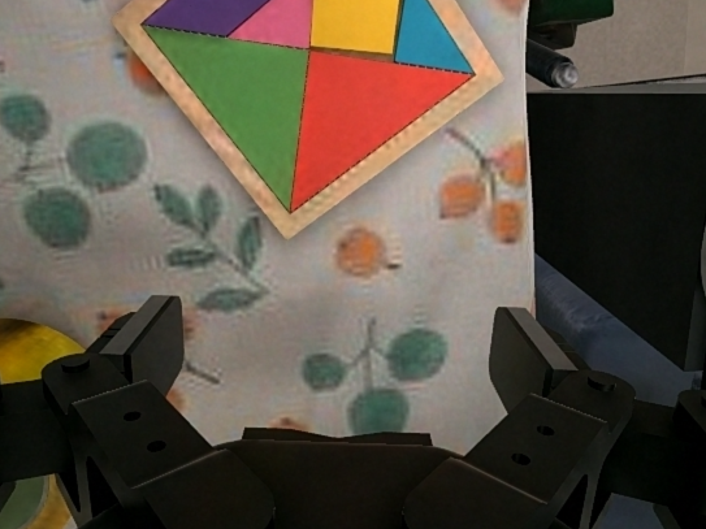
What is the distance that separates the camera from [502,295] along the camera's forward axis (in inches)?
10.83

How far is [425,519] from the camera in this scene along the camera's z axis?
2.43 inches

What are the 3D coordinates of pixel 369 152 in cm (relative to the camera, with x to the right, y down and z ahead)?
(0.7, -5.0, 24.4)

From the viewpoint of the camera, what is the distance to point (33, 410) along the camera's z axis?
0.323ft

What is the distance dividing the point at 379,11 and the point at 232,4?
0.061 m

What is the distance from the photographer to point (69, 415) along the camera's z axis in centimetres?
8.7

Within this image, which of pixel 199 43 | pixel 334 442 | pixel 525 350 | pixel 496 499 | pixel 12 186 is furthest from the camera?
pixel 12 186

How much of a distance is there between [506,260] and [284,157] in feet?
0.386

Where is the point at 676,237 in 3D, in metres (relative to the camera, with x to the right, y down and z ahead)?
(0.169, -0.014, 0.293)

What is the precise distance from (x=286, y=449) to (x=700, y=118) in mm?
273

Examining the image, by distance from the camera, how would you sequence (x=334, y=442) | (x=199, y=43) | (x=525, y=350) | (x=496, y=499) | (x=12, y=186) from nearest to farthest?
(x=496, y=499)
(x=334, y=442)
(x=525, y=350)
(x=199, y=43)
(x=12, y=186)

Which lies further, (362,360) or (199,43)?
(362,360)

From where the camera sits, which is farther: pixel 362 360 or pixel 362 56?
pixel 362 360

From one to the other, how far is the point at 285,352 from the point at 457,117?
0.465 feet

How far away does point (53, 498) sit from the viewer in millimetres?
243

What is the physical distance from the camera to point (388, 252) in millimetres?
266

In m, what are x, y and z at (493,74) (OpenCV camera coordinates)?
(0.060, -0.081, 0.236)

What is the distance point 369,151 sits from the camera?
0.244 m

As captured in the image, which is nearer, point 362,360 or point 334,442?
point 334,442

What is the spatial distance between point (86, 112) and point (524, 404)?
230mm

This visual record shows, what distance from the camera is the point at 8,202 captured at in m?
0.252

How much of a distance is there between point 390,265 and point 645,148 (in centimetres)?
16.8

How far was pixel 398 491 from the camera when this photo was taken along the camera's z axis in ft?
0.255
